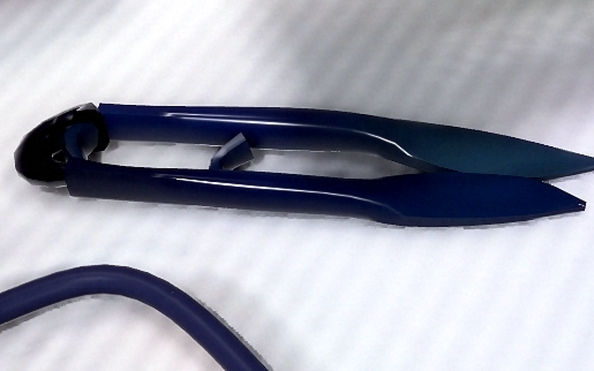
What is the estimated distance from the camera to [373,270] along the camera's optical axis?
20.9 centimetres

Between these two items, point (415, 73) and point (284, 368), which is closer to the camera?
point (284, 368)

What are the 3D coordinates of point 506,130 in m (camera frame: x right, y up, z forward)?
(0.043, 0.011, 0.230)

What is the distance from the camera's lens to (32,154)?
0.23 meters

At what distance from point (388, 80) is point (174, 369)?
0.08 metres

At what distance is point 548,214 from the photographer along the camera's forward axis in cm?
21.1

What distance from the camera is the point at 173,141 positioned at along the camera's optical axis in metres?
0.23

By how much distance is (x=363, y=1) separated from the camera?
0.856 feet

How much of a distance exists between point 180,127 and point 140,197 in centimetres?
1.7

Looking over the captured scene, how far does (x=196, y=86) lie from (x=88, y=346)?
69 mm

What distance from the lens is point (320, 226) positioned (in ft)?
0.71

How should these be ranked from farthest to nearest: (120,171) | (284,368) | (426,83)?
(426,83) → (120,171) → (284,368)

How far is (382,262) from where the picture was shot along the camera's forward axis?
0.690ft

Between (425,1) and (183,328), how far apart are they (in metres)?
0.10

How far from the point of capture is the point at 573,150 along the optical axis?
22.4cm

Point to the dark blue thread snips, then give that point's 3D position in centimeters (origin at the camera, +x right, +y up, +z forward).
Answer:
(483,187), at (3.6, 0.0, 21.4)

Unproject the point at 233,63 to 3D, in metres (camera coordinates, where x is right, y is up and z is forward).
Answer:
(-0.014, 0.027, 0.251)

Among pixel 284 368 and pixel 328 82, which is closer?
pixel 284 368
